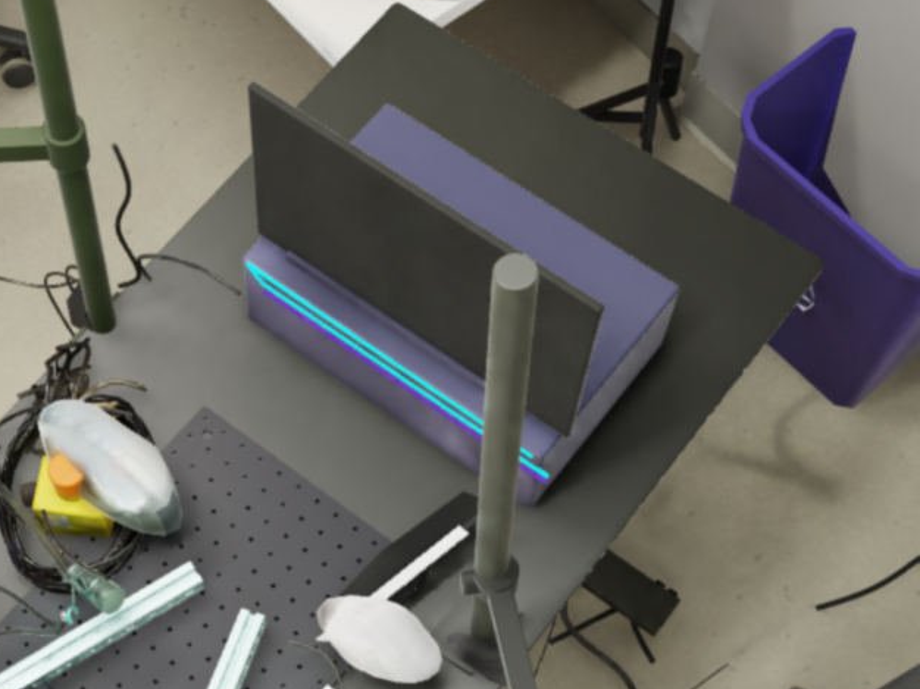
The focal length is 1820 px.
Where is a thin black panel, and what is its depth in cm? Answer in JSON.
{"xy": [401, 254], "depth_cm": 171.7}
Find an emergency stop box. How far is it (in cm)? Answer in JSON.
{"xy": [60, 485], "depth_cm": 178.6}
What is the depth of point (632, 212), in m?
2.04
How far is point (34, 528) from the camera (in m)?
1.80
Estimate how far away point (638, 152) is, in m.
2.07
